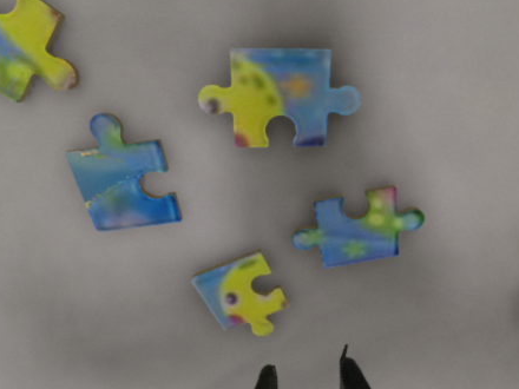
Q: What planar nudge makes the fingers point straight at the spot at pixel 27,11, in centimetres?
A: 7.5 cm to the left, 9.8 cm up
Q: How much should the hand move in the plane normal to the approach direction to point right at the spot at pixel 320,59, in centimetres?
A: 0.3 cm to the right, 8.6 cm up
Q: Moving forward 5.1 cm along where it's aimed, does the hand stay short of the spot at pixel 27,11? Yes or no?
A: no
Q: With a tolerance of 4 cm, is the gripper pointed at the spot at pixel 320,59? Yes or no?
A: no
